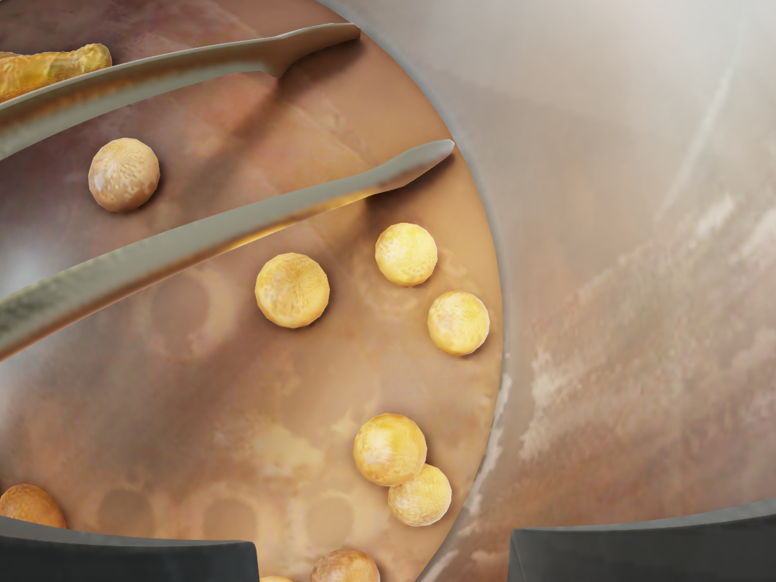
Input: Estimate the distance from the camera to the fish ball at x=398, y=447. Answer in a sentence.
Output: Along the camera's viewing axis, the fish ball at x=398, y=447 is 13.8 centimetres out.
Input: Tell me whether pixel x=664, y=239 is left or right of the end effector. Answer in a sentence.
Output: Aligning the TCP with pixel x=664, y=239 requires a shift to the right.
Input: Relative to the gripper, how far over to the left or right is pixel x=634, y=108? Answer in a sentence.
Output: The off-center distance of pixel x=634, y=108 from the gripper centerline is 7.8 centimetres right.
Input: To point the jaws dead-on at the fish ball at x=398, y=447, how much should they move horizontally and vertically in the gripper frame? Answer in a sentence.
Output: The end effector points straight at the fish ball at x=398, y=447 after shifting 0.1 centimetres right and 0.4 centimetres up.
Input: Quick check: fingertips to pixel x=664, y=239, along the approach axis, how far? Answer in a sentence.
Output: The approach-axis offset between the TCP and pixel x=664, y=239 is 5.1 centimetres.
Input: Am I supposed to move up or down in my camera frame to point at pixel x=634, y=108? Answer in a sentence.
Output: Pointing the TCP at pixel x=634, y=108 means moving it in the image up.
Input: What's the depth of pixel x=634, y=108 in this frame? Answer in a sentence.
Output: The range from the camera to pixel x=634, y=108 is 11.6 centimetres.
